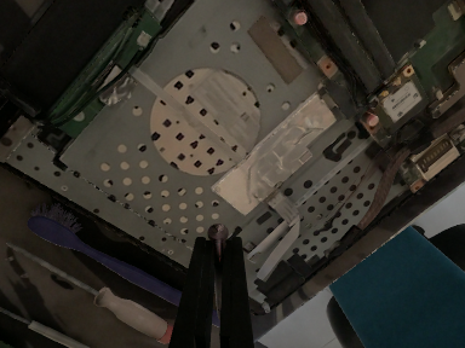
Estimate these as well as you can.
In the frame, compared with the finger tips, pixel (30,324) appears lower.
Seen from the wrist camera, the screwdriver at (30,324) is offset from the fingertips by 14 centimeters left.
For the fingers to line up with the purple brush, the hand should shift 10 centimeters left.
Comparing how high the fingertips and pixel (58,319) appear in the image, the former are higher.
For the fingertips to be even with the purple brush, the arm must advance 4 centimeters.
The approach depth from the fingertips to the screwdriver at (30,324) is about 3 centimeters.
